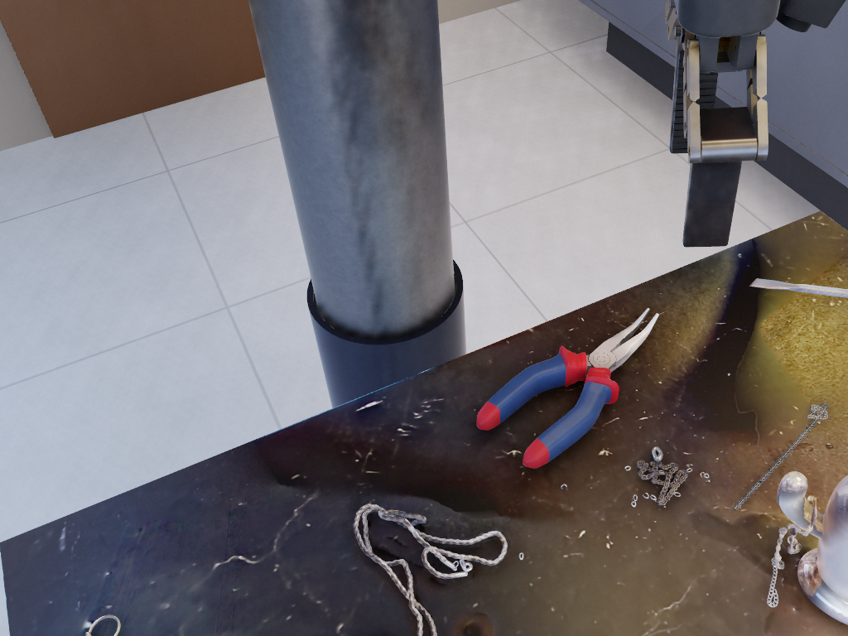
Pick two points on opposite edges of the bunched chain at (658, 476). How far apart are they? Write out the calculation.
True size ≈ 3.0 cm
Edge pixels: (640, 460), (675, 490)
Size in pixels = sqrt((675 - 640)^2 + (490 - 460)^2) = 46 px
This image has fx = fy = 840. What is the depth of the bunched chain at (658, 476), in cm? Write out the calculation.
Distance from the camera = focal length * true size / size in pixels = 840 * 3.0 / 46 = 54.8 cm
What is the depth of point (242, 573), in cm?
51.4
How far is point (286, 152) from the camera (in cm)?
77.5
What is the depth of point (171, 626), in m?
0.493
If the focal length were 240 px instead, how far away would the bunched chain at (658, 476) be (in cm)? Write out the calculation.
Distance from the camera = focal length * true size / size in pixels = 240 * 3.0 / 46 = 15.7 cm
